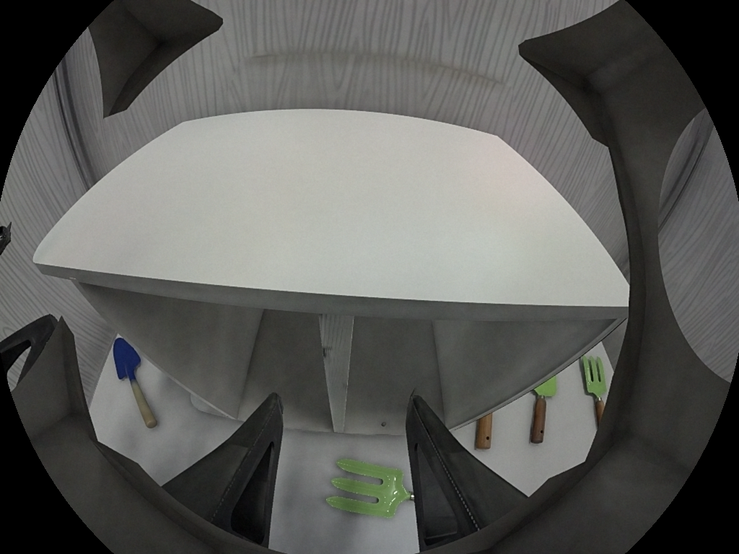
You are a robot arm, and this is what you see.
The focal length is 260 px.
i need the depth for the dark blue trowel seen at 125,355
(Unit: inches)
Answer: 12.4
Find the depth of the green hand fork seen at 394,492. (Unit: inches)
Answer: 10.1
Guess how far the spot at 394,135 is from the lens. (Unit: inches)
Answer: 7.5
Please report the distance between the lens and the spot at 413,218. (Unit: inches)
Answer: 4.3
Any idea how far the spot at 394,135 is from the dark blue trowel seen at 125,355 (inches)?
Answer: 21.8
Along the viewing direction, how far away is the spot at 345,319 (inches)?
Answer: 3.6
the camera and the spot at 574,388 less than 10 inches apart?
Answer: nope
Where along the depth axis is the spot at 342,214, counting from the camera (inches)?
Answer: 4.2
